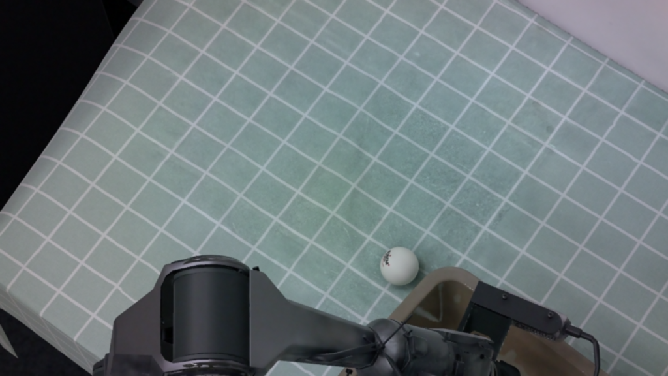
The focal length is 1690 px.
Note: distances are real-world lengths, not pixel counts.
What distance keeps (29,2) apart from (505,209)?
81.1cm

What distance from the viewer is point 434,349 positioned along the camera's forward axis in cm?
141.8

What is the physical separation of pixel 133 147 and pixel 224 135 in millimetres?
101

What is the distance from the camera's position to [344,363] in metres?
1.382

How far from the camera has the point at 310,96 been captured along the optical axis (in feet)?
6.174

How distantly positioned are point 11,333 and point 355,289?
93.6 cm

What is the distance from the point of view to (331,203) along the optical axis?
71.82 inches

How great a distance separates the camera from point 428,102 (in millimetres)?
1872

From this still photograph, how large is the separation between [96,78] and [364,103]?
1.022 feet

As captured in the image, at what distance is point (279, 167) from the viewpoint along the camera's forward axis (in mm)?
1847

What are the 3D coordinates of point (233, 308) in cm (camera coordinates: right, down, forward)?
(-7.8, 9.3, 131.4)

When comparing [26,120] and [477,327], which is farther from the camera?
[26,120]

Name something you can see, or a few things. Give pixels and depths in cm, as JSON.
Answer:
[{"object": "white table tennis ball", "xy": [398, 267], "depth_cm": 175.3}]

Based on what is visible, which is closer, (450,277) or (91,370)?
(450,277)

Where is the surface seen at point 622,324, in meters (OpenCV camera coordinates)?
(0.299, 0.142, 1.757)

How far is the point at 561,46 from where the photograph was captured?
1890 millimetres

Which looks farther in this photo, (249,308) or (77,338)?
(77,338)

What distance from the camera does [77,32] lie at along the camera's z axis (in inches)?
96.64
